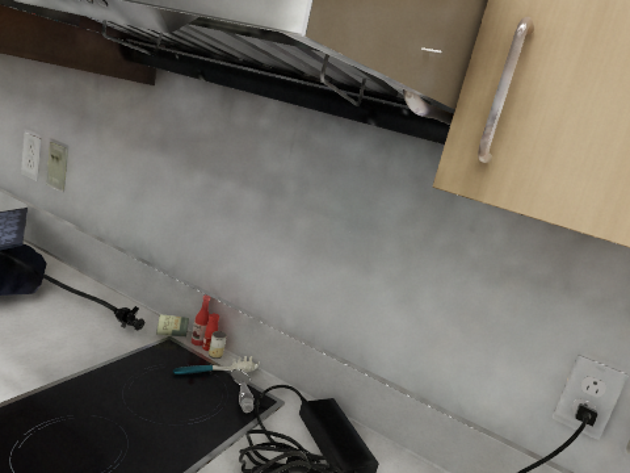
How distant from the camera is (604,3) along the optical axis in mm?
324

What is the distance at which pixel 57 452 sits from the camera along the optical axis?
670 millimetres

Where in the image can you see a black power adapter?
(331, 436)

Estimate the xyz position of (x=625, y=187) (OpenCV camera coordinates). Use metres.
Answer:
(0.230, -0.036, 0.330)

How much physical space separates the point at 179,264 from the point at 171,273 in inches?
1.22

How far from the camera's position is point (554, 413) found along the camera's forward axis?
0.700 metres

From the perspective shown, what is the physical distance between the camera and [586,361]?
66.8 cm

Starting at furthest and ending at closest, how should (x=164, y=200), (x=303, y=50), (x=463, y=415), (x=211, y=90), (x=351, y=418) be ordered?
(x=164, y=200) > (x=211, y=90) > (x=351, y=418) > (x=463, y=415) > (x=303, y=50)

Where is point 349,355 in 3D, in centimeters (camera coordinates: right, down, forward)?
(6.7, 22.3, 87.8)

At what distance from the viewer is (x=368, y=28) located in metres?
0.224

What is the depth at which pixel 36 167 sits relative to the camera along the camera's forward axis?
50.74 inches

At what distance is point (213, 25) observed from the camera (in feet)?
1.398

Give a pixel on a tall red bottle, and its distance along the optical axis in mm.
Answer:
(202, 318), 991 mm

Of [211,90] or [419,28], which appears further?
[211,90]

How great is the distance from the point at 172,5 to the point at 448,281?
0.643 m

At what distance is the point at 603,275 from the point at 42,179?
1.312 m

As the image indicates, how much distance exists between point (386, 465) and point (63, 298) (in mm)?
776

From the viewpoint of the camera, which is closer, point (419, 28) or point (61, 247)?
point (419, 28)

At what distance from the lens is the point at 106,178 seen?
1.159 m

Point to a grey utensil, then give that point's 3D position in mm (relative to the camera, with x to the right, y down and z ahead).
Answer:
[243,381], at (-133, 273, 896)
